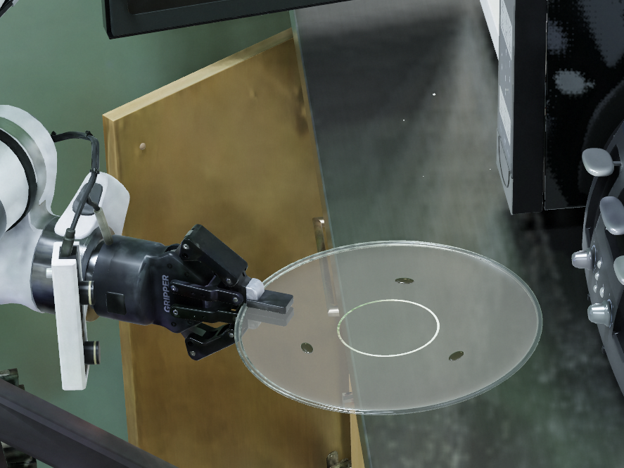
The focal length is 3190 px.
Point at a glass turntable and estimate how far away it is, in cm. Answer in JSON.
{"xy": [412, 356], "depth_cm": 269.3}
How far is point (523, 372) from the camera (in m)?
2.81
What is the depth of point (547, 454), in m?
2.70
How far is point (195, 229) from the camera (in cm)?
277.1
